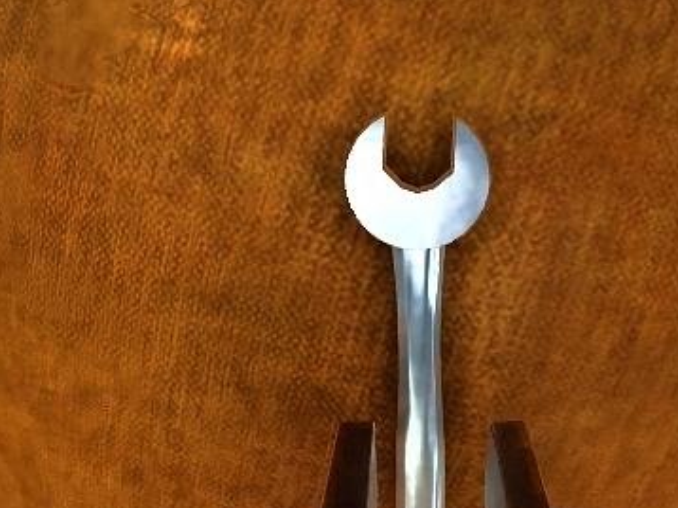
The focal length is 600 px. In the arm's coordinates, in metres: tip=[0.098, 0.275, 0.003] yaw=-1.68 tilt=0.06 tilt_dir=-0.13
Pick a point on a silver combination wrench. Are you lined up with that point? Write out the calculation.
Silver combination wrench: at (432, 205)
Where the gripper would land: (426, 435)
Offset right in the image ~ 0.000 m
Offset up in the image ~ 0.052 m
Image right, in the arm's axes = (cos(yaw), sin(yaw)) = (cos(-1.68), sin(-1.68)) = (-0.109, -0.994)
Image up, in the arm's axes = (-sin(yaw), cos(yaw)) = (0.994, -0.109)
Move = offset right * image right + offset up * image up = 0.000 * (-0.109, -0.994) + 0.052 * (0.994, -0.109) = (0.052, -0.006) m
Goal = tip + move = (0.098, 0.275) + (0.052, -0.006) = (0.150, 0.269) m
Length of the move = sqrt(0.052**2 + (-0.006)**2) = 0.052 m
Lined up (within 0.02 m)? 0.052 >= 0.02, so no
